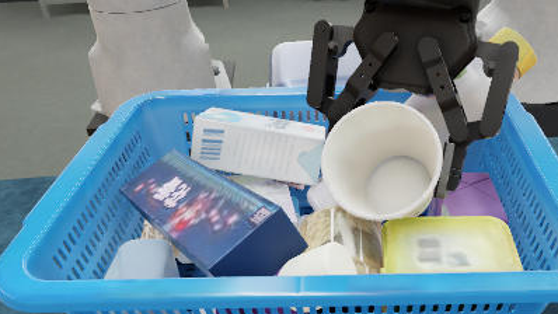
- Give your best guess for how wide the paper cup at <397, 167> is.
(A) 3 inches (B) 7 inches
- (A)
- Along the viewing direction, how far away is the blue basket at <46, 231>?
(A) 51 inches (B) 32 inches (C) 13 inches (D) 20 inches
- (C)
